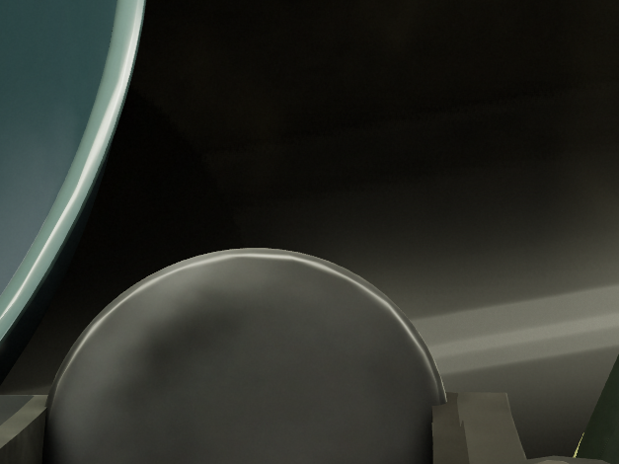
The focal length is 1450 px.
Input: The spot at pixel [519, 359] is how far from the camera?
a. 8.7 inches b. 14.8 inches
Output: b.
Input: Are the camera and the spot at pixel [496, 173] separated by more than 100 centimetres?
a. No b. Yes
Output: a.
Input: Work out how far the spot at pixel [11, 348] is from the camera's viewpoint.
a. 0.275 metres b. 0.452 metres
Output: a.
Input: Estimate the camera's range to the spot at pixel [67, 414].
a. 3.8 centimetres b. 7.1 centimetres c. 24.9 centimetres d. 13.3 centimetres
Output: d.
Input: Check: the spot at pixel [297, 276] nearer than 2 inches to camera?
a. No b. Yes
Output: a.
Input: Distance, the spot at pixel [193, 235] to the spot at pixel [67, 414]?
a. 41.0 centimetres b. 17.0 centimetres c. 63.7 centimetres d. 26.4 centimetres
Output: d.
